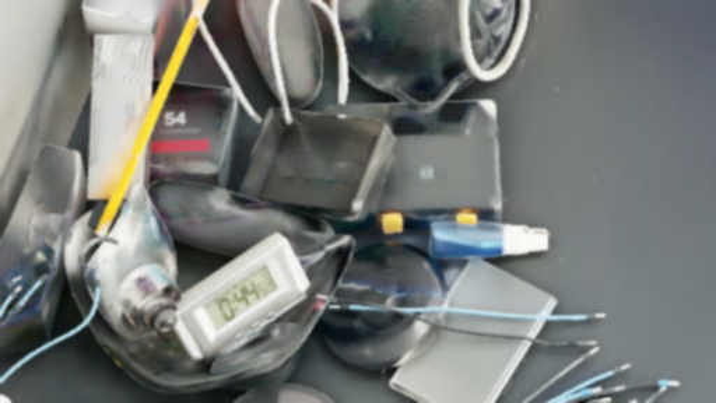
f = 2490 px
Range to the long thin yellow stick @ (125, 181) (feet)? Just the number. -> 6.3
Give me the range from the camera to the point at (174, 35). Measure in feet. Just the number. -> 6.7
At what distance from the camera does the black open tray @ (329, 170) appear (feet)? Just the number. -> 6.5
